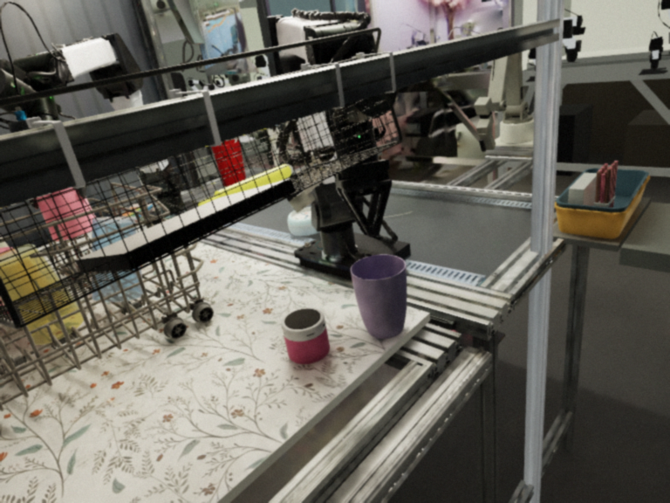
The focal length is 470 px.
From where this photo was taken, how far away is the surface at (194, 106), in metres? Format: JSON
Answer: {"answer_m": 0.284}
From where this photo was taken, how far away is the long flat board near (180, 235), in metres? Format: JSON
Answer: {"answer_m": 0.307}
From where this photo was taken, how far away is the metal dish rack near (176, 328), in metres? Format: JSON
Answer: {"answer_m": 0.747}
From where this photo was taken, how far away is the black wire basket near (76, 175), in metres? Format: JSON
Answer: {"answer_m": 0.242}
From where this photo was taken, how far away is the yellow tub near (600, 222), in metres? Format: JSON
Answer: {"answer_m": 0.839}
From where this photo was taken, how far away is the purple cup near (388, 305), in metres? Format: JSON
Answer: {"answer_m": 0.636}
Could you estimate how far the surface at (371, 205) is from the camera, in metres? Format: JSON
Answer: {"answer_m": 0.688}
